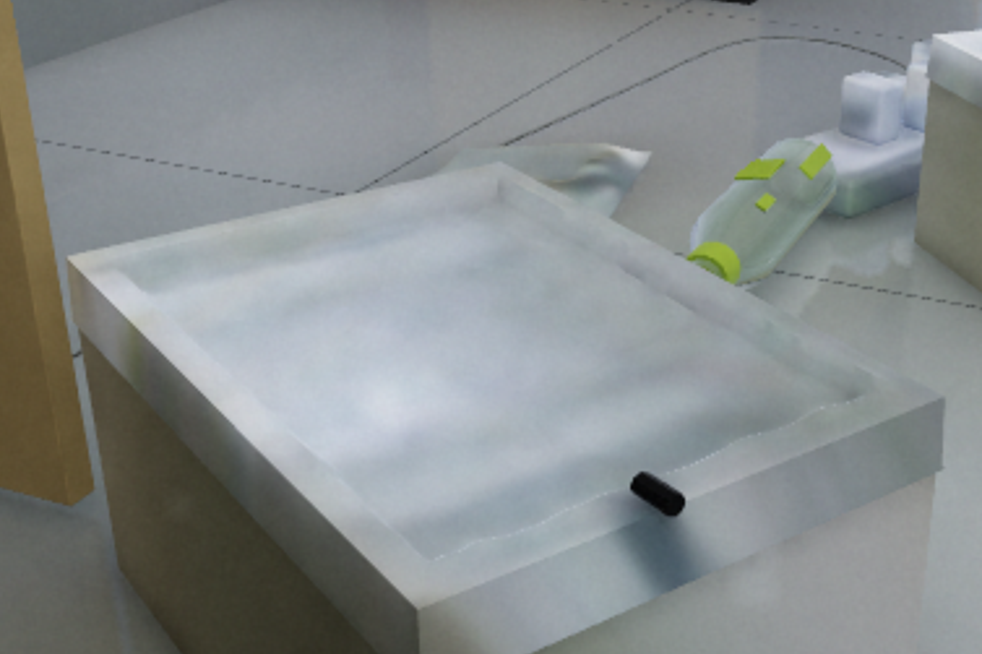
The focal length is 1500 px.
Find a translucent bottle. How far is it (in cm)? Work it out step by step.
Location: (743, 220)
Endpoints: (733, 185), (799, 239)
Apparent span = sqrt((799 - 733)**2 + (239 - 185)**2) = 85 px
Actual span ~ 5.5 cm
Depth = focal length * actual span / apparent span = 1500 * 5.5 / 85 = 97.1 cm
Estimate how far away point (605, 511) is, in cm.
43.1
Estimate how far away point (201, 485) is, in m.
0.515
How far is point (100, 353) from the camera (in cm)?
58.0
